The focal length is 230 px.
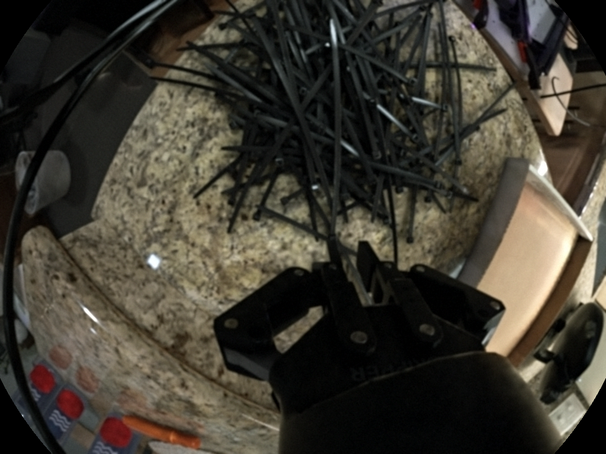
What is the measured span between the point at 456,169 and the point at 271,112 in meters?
0.18

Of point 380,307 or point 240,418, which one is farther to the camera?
point 240,418

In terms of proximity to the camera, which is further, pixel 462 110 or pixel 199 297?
pixel 199 297

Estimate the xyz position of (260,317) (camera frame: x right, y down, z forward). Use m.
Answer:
(-0.017, 0.035, 0.085)

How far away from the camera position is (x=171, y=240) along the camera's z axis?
0.23 meters

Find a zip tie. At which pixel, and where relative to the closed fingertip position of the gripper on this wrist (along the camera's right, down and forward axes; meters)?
[332,29], offset (-0.010, -0.167, -0.040)

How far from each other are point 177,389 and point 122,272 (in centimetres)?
13.5

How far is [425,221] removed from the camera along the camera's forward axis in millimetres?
218

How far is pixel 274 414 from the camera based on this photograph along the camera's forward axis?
198mm

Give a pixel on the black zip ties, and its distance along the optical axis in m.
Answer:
(392, 167), 0.173 m

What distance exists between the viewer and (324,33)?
0.14 m

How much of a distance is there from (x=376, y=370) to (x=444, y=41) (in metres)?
0.27

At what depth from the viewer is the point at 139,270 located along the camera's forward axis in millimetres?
220

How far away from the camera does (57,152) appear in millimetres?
894

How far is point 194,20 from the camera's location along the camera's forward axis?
762 mm

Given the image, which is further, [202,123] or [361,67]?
[202,123]

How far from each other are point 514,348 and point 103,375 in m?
0.70

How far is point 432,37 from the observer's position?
15.3 centimetres

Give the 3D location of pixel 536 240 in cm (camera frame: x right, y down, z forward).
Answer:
(34.9, 2.0, 22.3)
